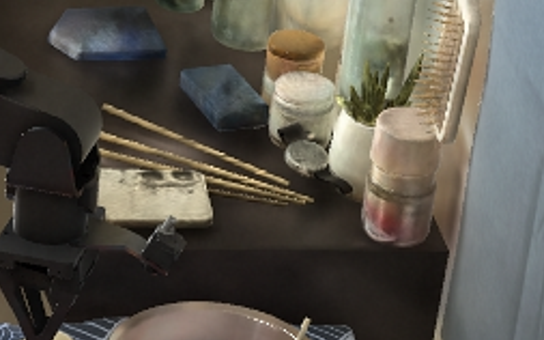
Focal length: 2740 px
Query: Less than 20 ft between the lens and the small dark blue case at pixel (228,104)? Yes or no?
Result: Yes
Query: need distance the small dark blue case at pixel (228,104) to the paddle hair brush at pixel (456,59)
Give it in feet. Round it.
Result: 1
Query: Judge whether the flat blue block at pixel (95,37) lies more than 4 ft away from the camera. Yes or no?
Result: Yes
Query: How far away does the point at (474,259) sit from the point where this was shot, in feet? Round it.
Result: 7
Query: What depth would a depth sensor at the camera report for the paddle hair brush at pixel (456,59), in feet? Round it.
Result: 7
